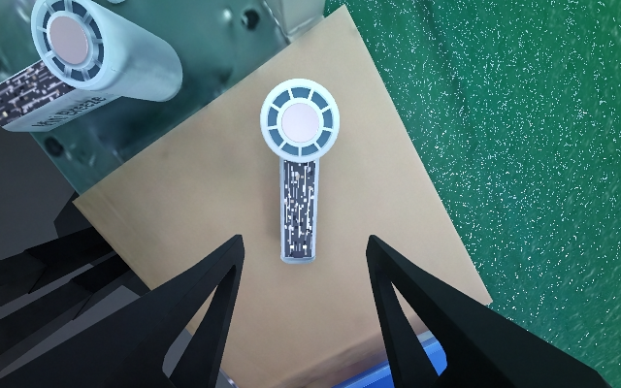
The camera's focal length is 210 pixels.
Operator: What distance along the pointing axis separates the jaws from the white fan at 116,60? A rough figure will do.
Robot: around 0.07 m
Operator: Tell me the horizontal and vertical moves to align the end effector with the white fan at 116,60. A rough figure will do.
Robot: left by 0.12 m, up by 0.08 m
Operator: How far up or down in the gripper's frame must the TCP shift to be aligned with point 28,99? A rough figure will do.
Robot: up by 0.06 m
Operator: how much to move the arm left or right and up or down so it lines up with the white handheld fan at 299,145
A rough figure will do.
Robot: left by 0.00 m, up by 0.04 m
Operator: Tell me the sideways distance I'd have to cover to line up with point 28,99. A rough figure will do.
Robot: left by 0.21 m
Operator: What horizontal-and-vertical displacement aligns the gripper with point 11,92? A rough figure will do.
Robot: left by 0.22 m, up by 0.06 m
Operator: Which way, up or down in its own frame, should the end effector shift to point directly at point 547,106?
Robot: up
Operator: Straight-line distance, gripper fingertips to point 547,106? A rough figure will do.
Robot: around 0.30 m
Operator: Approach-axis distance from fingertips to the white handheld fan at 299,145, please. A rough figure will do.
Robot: around 0.05 m
